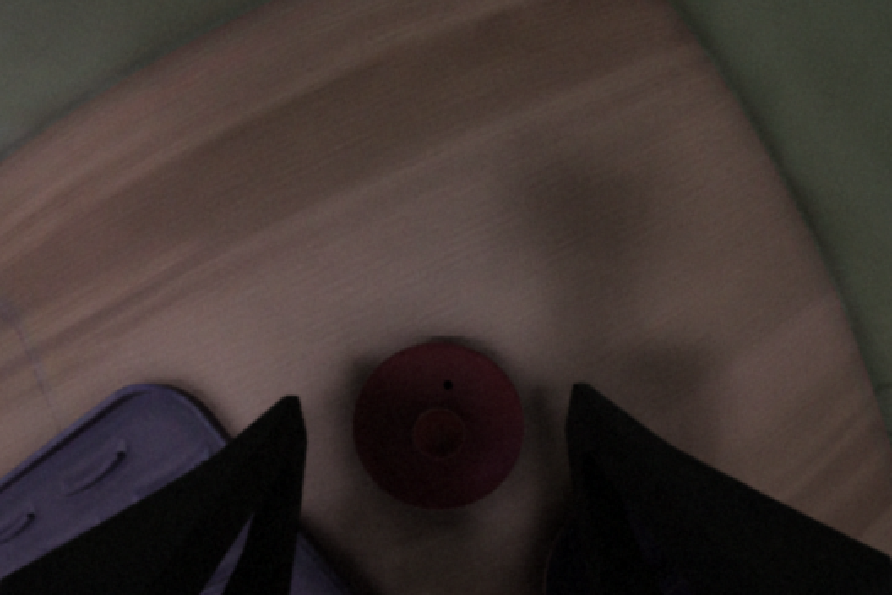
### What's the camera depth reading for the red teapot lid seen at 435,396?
133 mm

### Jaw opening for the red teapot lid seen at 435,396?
45 mm

